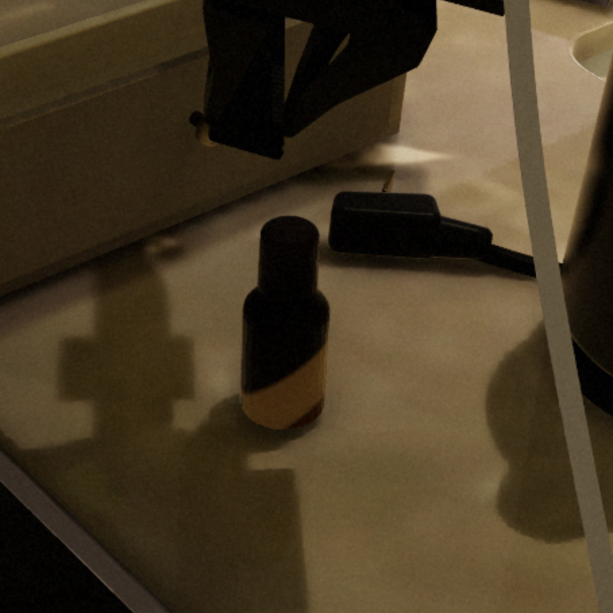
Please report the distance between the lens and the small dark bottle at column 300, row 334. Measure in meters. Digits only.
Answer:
0.707
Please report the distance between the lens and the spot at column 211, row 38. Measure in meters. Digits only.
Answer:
0.607
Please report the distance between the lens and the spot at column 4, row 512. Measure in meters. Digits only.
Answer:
0.972
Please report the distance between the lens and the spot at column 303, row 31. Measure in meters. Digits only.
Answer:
0.815
